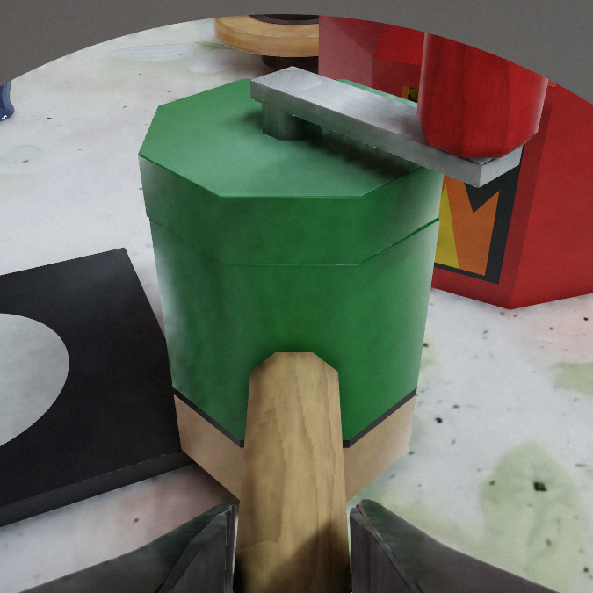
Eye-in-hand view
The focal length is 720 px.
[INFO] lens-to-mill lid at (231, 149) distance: 14.0 cm
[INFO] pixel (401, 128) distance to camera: 12.4 cm
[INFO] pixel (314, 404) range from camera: 13.3 cm
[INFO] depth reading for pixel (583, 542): 17.2 cm
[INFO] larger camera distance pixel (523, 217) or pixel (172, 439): pixel (523, 217)
